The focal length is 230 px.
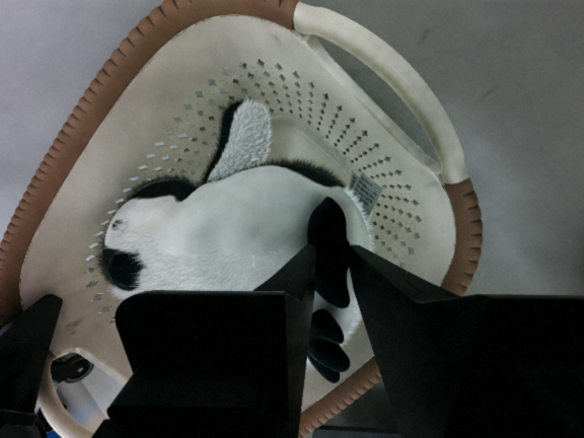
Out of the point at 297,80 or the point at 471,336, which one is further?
the point at 297,80

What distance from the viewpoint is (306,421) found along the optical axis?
15.2 cm

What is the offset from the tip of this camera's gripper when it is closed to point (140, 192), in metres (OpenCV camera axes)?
(-0.135, -0.038, 0.071)

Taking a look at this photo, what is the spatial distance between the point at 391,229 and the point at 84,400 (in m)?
1.873

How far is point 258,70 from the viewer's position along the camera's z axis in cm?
17.1

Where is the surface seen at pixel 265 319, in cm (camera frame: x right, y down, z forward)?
(-0.4, 1.7, 3.7)

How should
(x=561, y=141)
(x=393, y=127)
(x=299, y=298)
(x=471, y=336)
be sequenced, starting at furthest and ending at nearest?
(x=561, y=141)
(x=393, y=127)
(x=299, y=298)
(x=471, y=336)

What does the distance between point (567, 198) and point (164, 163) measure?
0.354 m

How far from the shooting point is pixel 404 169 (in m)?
0.153

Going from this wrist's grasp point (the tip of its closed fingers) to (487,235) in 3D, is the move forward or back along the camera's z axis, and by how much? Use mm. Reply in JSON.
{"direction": "forward", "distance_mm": 110}

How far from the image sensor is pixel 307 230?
11.3 cm

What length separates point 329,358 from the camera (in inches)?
4.46

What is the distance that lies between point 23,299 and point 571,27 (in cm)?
45.0

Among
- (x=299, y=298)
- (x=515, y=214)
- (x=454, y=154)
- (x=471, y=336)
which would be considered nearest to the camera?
(x=471, y=336)

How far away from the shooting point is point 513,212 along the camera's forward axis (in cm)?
20.5

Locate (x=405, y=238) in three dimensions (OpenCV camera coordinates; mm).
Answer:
(98, 17, 188)

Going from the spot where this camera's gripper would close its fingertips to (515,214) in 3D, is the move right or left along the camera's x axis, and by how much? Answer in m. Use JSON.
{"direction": "right", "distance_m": 0.196}

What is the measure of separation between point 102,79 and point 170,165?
9.6 cm

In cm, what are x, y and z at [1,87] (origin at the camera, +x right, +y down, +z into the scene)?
(-18.7, -8.5, 15.6)

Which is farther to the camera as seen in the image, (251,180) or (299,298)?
(251,180)

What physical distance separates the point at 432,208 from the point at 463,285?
0.049 meters

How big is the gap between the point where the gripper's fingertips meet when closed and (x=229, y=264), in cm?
5.0

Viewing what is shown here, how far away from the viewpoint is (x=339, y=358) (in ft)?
0.366

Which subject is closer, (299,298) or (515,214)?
(299,298)

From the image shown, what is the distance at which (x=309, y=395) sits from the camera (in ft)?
0.536

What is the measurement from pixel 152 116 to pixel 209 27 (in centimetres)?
6.8

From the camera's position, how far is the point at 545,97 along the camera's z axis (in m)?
0.176
